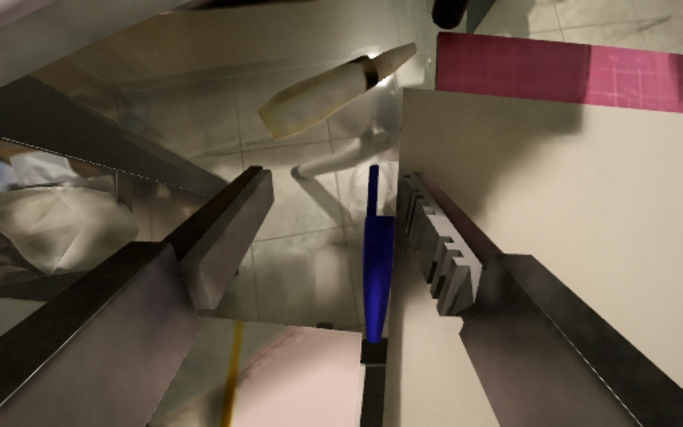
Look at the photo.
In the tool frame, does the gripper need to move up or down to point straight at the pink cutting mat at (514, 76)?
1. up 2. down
1
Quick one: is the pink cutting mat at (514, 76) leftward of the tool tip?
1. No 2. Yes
1
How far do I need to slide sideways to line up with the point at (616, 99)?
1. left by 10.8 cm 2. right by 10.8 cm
2
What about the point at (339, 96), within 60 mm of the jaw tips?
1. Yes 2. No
1
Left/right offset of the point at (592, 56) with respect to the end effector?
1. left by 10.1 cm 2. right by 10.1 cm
2
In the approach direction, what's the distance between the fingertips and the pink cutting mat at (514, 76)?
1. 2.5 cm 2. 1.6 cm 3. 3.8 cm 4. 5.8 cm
3
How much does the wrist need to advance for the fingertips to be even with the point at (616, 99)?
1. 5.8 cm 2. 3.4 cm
2
